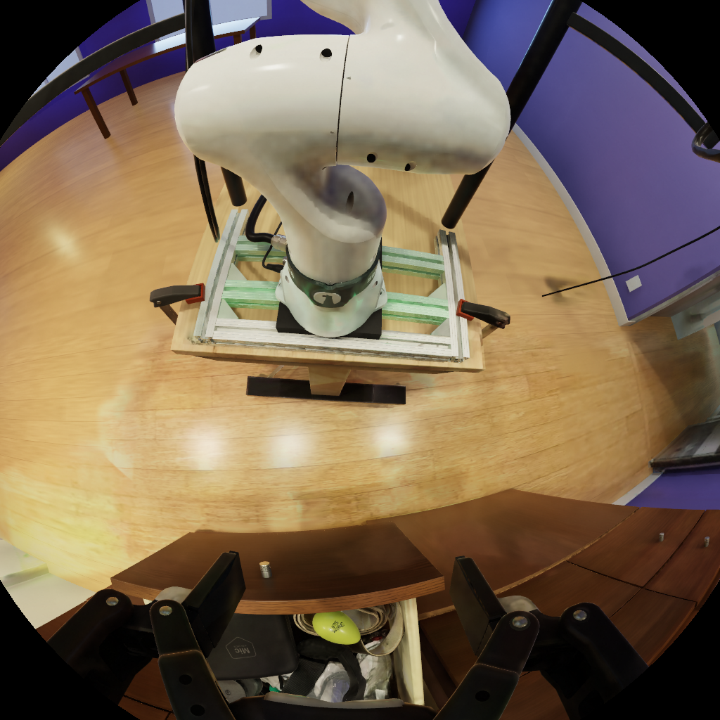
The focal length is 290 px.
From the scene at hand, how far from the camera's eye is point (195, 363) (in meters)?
1.160

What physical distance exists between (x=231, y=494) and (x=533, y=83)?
1466 millimetres

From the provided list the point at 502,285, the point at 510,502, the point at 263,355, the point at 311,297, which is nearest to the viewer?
the point at 311,297

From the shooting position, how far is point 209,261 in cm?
51.6

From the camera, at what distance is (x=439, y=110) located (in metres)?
0.124

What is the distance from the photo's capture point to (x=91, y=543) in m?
0.820

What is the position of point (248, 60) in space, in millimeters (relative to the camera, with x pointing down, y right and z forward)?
(-178, -66, 97)

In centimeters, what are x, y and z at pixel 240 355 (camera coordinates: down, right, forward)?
(-0.8, -20.9, 48.2)

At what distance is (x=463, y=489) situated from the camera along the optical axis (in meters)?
1.146

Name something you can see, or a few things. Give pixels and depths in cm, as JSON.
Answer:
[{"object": "yellow egg", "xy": [336, 623], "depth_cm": 20.4}]

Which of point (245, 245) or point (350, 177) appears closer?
point (350, 177)

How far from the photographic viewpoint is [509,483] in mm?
1173

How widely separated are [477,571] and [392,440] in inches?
44.50

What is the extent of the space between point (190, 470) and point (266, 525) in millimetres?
398

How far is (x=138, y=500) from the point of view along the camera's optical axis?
949 mm

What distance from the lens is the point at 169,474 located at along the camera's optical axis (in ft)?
3.320

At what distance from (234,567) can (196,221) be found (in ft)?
5.885

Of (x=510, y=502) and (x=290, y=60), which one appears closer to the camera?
(x=290, y=60)
